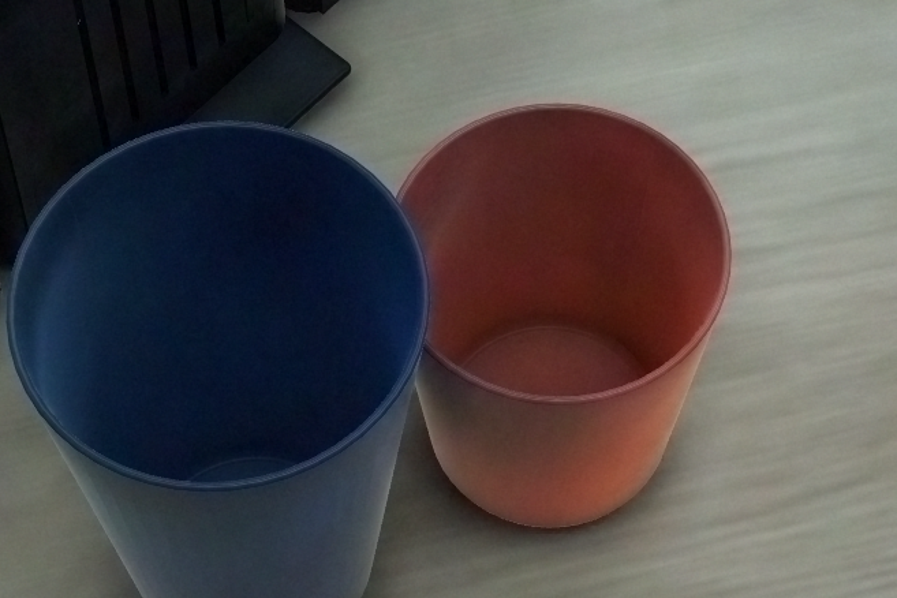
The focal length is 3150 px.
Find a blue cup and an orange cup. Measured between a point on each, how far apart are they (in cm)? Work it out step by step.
Blue cup: at (286, 322), depth ~ 70.0 cm
Orange cup: at (582, 268), depth ~ 73.9 cm
Difference across the image ~ 7.0 cm
Depth difference = 73.9 - 70.0 = 3.9 cm
Distance = sqrt(difference across the image**2 + depth difference**2) = sqrt(7.0**2 + 3.9**2) = 8.0 cm
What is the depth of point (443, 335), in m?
0.737
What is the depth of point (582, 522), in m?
0.730
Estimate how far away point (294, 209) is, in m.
0.666
